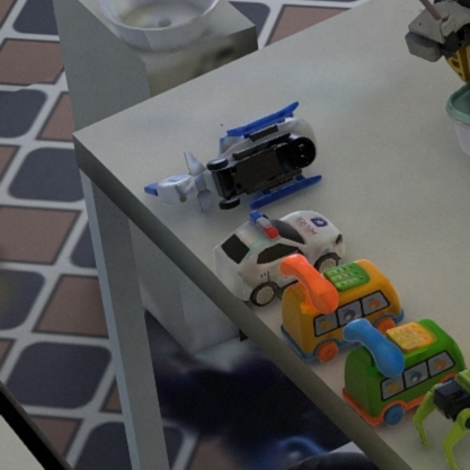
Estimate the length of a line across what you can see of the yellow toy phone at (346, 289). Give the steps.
Physical size ~ 11.4 cm
Opposite edges: (282, 321), (382, 273)
Size in pixels = sqrt((382 - 282)**2 + (321 - 273)**2) = 111 px
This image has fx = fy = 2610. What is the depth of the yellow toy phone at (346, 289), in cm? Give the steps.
Distance from the camera = focal length * physical size / size in pixels = 2610 * 11.4 / 111 = 268.1 cm
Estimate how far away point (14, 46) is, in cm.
460.5
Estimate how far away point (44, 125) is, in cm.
440.0
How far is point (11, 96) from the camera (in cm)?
447.9
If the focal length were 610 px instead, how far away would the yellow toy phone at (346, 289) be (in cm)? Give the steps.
Distance from the camera = focal length * physical size / size in pixels = 610 * 11.4 / 111 = 62.6 cm
